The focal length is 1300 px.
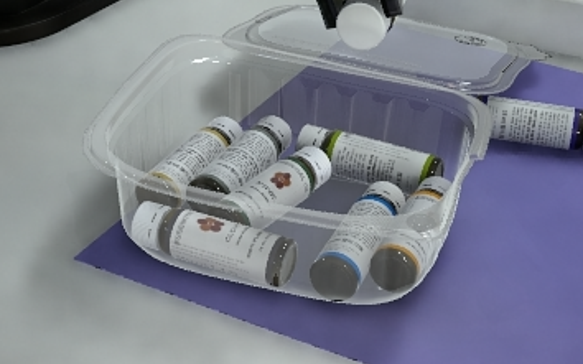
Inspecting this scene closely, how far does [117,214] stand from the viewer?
67.2cm

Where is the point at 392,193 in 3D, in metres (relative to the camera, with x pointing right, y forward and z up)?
(0.051, 0.649, -0.006)

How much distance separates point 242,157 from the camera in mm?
672

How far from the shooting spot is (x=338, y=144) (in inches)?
27.07

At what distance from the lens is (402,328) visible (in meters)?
0.597

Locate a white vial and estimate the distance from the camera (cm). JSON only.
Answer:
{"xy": [549, 121], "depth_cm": 72.6}

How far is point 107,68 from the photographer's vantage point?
2.658 feet

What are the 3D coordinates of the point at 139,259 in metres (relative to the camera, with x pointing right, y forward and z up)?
(-0.074, 0.636, -0.038)

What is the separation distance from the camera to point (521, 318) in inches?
23.85

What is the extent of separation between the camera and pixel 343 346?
1.917 ft

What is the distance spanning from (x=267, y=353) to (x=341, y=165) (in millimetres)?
140

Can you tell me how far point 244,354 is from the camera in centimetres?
58.0
